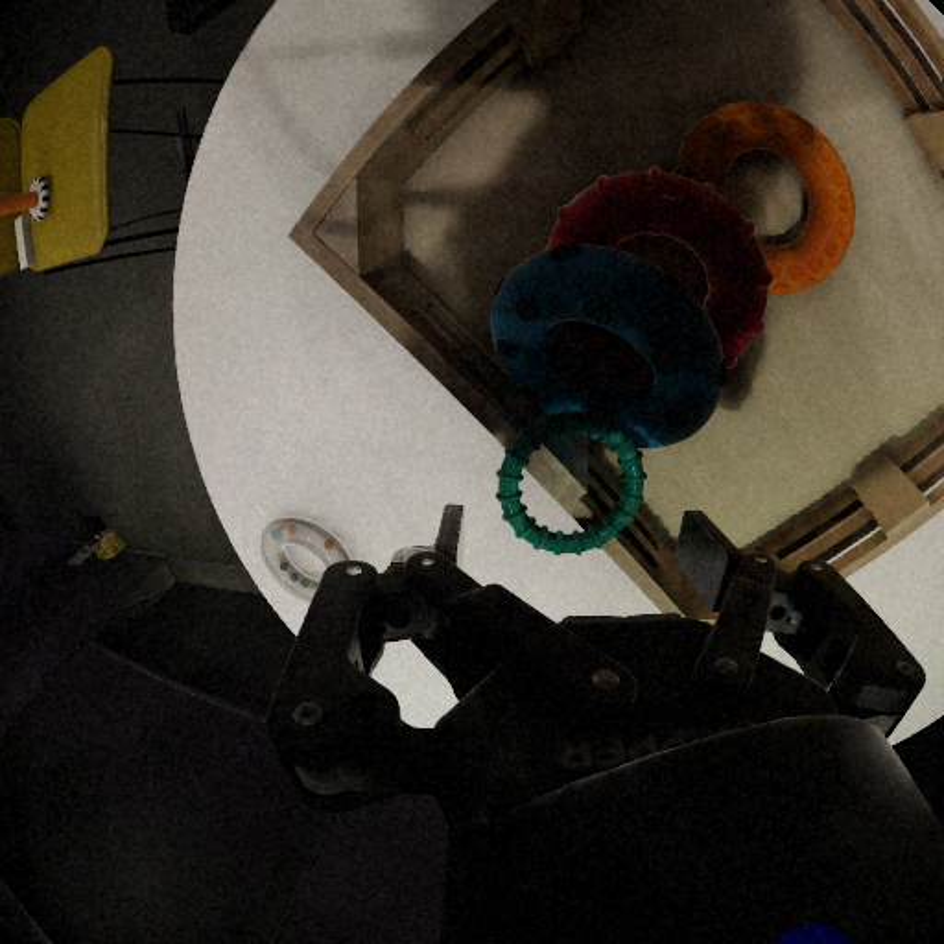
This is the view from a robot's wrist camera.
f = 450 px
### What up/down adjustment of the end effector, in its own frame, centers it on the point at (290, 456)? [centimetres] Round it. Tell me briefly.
It's 2 cm down in the gripper's frame.

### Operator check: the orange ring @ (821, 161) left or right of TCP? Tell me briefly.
I'm going with right.

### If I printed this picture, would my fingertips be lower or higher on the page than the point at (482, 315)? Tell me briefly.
The fingertips are lower in the picture.

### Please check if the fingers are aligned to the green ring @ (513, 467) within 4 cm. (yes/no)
yes

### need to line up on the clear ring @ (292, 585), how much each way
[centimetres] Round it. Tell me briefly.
Jog 19 cm to the left and 13 cm down.

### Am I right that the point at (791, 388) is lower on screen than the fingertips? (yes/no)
No.

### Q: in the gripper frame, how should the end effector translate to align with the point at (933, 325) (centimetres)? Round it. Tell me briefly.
21 cm to the right and 10 cm up.

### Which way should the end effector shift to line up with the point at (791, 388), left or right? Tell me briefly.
Hmm, right.

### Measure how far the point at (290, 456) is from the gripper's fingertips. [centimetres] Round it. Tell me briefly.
Around 20 cm, I'd say.

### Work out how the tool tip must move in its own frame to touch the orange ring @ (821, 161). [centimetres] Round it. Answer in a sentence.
Go 11 cm to the right, 15 cm up and 1 cm forward.

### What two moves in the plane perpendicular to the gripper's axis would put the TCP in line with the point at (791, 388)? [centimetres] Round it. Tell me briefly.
Shift 12 cm to the right and 5 cm up.

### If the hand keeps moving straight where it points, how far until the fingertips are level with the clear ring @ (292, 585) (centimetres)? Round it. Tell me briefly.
That'd be 12 cm.

